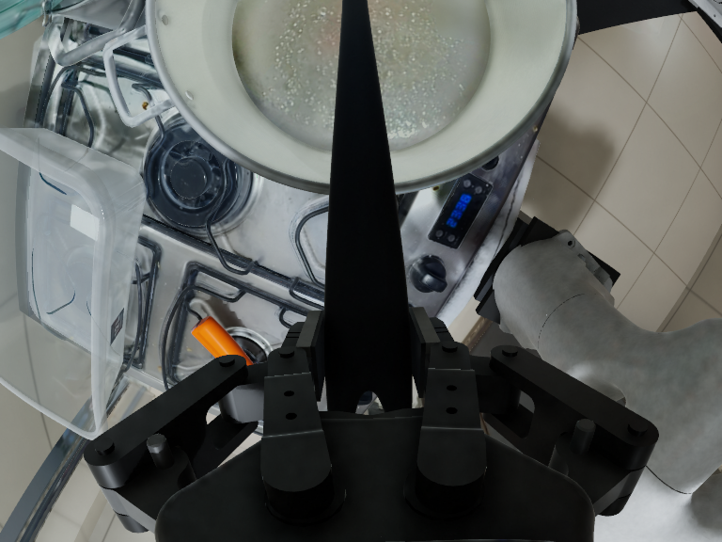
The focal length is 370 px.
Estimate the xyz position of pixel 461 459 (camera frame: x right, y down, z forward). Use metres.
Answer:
(0.017, 0.032, 0.056)

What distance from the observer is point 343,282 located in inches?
5.75

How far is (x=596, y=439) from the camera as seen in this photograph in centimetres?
6.8

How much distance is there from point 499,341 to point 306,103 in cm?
125.3

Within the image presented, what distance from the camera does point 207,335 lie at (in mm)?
429

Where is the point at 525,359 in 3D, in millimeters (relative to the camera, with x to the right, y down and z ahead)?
(49, 26, 101)

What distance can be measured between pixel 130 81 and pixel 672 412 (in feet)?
2.113

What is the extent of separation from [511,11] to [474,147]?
15.1 centimetres

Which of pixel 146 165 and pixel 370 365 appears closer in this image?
pixel 370 365

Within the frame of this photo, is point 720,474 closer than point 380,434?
No

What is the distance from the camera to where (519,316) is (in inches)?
18.21

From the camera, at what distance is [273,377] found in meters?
0.089

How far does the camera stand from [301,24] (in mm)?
299

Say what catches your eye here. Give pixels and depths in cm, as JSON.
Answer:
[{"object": "black burner cap", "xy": [185, 181], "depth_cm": 38.5}, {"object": "black spatula", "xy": [363, 235], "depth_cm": 15.1}]

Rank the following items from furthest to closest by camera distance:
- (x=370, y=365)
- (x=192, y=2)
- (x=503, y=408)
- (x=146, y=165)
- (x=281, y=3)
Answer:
(x=146, y=165), (x=281, y=3), (x=192, y=2), (x=370, y=365), (x=503, y=408)

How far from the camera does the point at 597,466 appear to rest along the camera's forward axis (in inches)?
2.51

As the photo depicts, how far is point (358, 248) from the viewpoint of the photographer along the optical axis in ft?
0.490

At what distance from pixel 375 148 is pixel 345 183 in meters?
0.024
